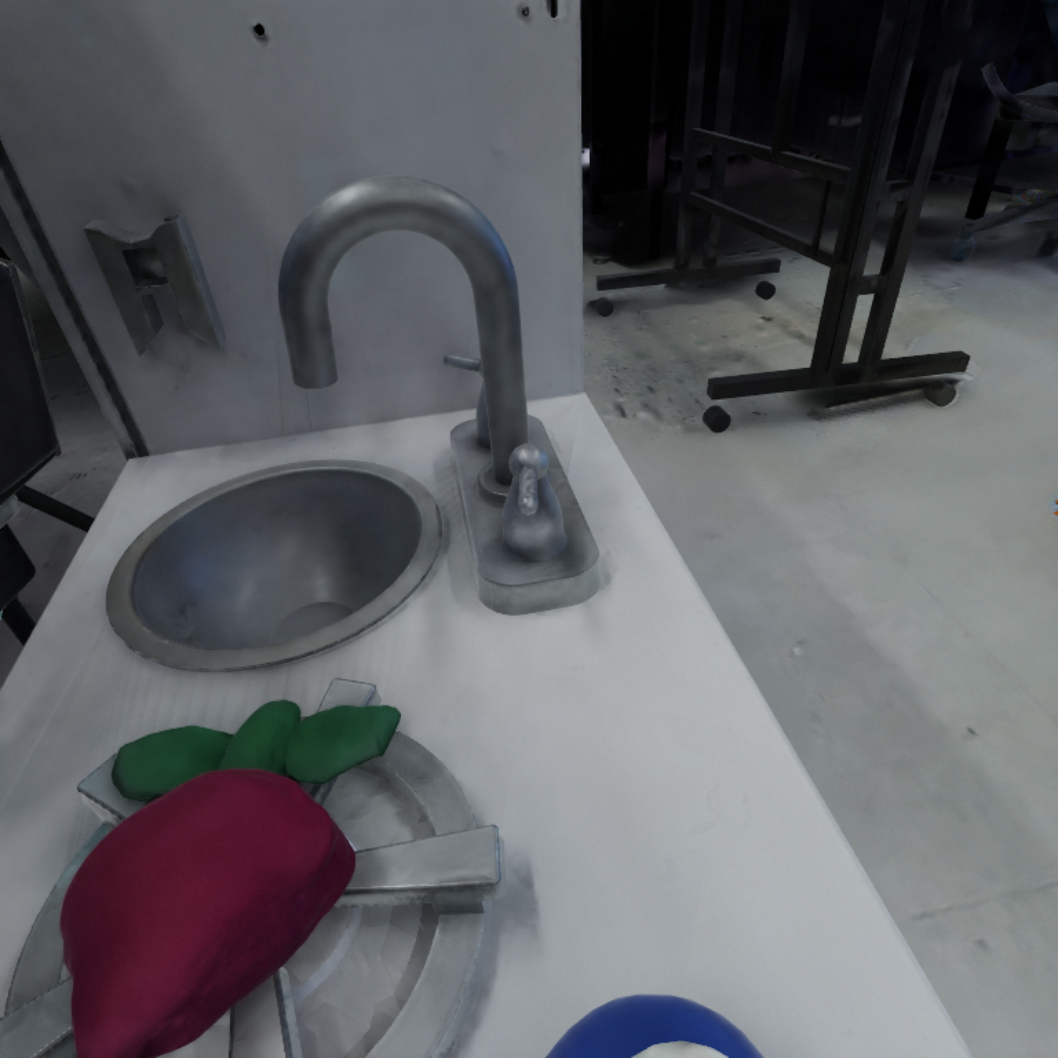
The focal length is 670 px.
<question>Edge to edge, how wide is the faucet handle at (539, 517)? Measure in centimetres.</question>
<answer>2.4 cm</answer>
